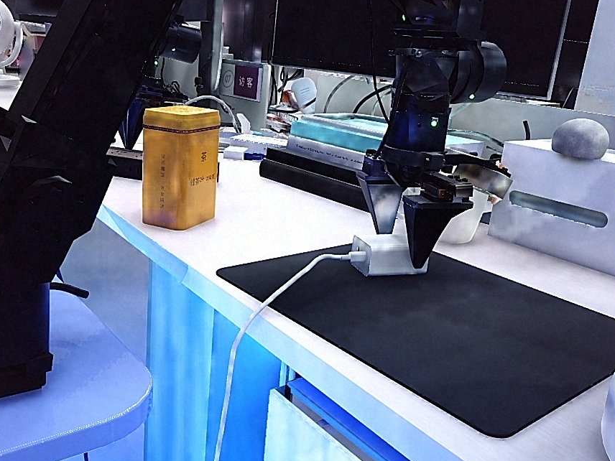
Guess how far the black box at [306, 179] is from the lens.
about 93.7 cm
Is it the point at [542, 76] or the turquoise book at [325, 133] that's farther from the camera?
the turquoise book at [325, 133]
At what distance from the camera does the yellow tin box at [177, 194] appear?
about 68.3 cm
